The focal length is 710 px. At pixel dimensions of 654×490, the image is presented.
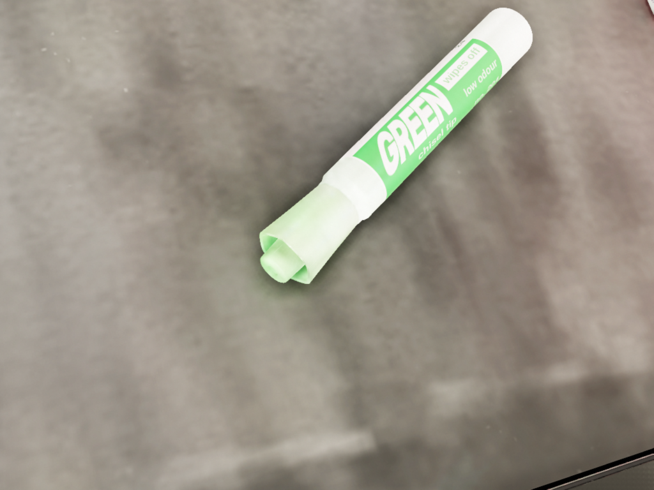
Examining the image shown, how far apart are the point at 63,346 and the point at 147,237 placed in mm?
37

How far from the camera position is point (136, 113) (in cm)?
21.5

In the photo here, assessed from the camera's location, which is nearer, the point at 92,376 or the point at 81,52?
the point at 92,376

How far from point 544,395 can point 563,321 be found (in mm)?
25

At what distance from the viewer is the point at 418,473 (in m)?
0.188

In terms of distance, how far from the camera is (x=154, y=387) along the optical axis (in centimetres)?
18.4

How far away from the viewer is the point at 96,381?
182 mm

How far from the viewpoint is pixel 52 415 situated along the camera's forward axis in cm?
17.7

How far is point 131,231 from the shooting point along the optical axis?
0.200 m

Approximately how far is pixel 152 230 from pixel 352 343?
0.065 meters

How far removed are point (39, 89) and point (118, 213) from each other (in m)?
0.048

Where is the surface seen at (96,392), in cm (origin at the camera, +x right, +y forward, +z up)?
(-5.9, 18.1, -3.8)

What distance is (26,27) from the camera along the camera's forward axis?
0.220m

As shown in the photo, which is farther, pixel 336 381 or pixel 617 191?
pixel 617 191

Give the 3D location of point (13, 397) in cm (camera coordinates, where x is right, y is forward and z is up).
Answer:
(-7.8, 17.7, -3.8)

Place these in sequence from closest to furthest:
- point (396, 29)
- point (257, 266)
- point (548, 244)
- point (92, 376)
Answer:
point (92, 376), point (257, 266), point (548, 244), point (396, 29)

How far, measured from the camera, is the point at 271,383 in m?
0.190

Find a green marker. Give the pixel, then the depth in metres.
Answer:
(386,171), 0.203 metres
